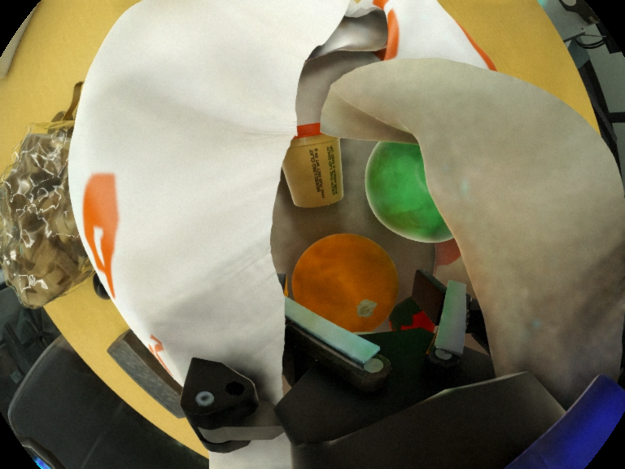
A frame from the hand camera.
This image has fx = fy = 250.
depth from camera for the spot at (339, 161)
6.3 in
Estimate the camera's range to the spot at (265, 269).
3.0 in
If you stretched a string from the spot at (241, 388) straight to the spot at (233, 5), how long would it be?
5.9 in
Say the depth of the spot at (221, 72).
2.8 in
